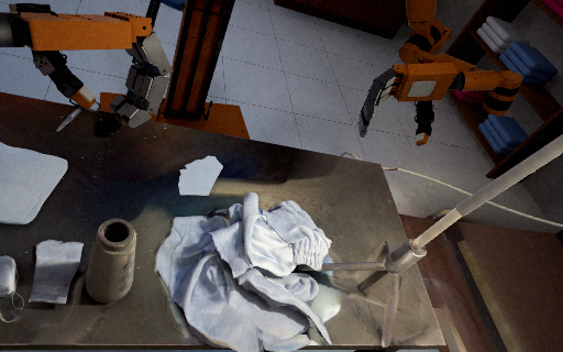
**Question:** What's the straight distance from the thread cone at [110, 237] over to the stand at [406, 253]?
A: 195 millimetres
B: 380 millimetres
**Answer:** B

**Question:** how far is it the small silver scissors at [79, 109] to the fabric scrap at [62, 257]
A: 138 millimetres
B: 280 millimetres
C: 567 millimetres
**Answer:** B

**Question:** Is the small silver scissors at [79, 109] less than 400 millimetres from the camera?
A: No
B: Yes
**Answer:** A

**Question:** How far away does the stand at [406, 253] sit from the point where this was shot?
A: 1127 millimetres
B: 541 millimetres
C: 260 millimetres
**Answer:** B

